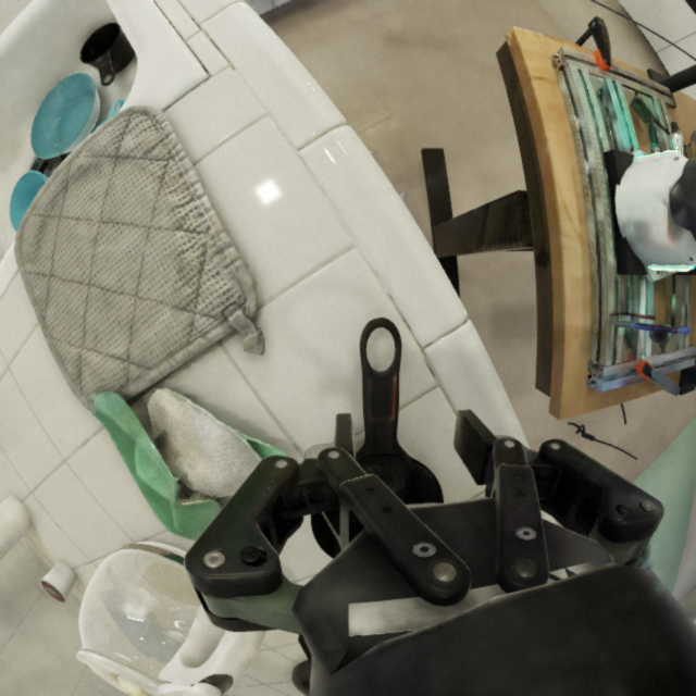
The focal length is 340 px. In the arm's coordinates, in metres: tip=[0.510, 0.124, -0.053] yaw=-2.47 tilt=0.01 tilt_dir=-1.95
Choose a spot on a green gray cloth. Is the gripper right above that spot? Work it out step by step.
Green gray cloth: pixel (182, 427)
Where the gripper would land: (395, 408)
Gap right in the image: about -0.144 m
Gap up in the image: about -0.026 m
Image right, in the arm's axes = (cos(yaw), sin(yaw)) = (cos(-2.47), sin(-2.47)) = (-0.783, -0.622)
Image up, in the arm's axes = (-sin(yaw), cos(yaw)) = (0.622, -0.783)
Move = gap right * image right + gap up * image up = -0.144 * (-0.783, -0.622) + (-0.026) * (0.622, -0.783) = (0.097, 0.110) m
Target = tip + move = (0.510, 0.124) + (0.097, 0.110) = (0.607, 0.234) m
Length of the move = sqrt(0.097^2 + 0.110^2) = 0.147 m
Lined up (within 0.02 m)? 0.147 >= 0.02, so no
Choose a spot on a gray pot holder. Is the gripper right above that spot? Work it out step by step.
Gray pot holder: pixel (137, 293)
Where the gripper would land: (395, 408)
Gap right in the image: about -0.172 m
Gap up in the image: about 0.069 m
Image right, in the arm's axes = (cos(yaw), sin(yaw)) = (cos(-2.47), sin(-2.47)) = (-0.783, -0.622)
Image up, in the arm's axes = (-sin(yaw), cos(yaw)) = (0.622, -0.783)
Move = gap right * image right + gap up * image up = -0.172 * (-0.783, -0.622) + 0.069 * (0.622, -0.783) = (0.178, 0.053) m
Target = tip + move = (0.510, 0.124) + (0.178, 0.053) = (0.688, 0.177) m
Length of the move = sqrt(0.178^2 + 0.053^2) = 0.186 m
Lined up (within 0.02 m)? 0.186 >= 0.02, so no
